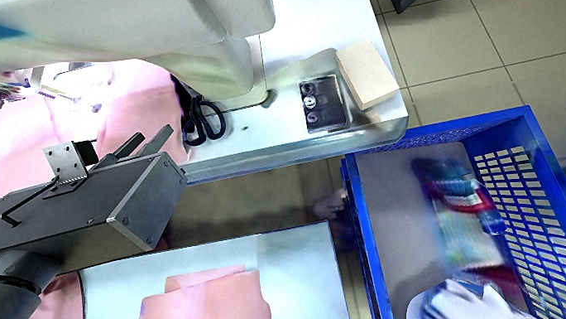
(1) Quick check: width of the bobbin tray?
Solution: Looks like 69 millimetres.
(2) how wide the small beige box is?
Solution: Something like 71 millimetres.
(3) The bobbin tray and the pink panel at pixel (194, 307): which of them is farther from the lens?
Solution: Farther: the pink panel
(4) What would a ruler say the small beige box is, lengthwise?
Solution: Around 114 millimetres long.
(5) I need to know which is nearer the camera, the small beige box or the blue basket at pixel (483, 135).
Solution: Looks like the small beige box.
